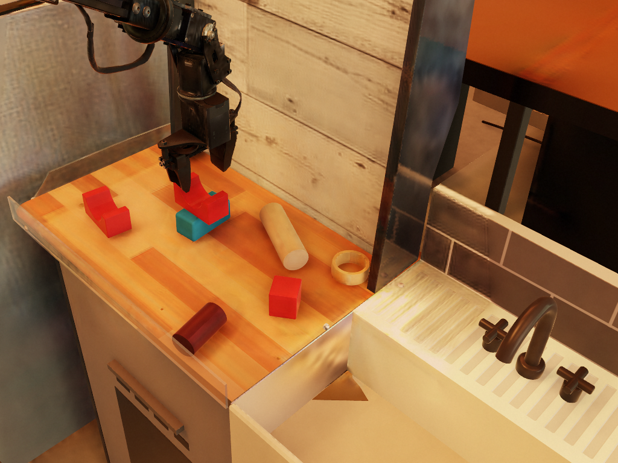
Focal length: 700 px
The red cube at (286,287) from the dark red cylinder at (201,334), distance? 97 millimetres
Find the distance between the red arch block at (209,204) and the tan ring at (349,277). 170 millimetres
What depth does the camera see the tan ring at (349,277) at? 744 millimetres
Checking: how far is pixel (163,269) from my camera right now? 762 millimetres
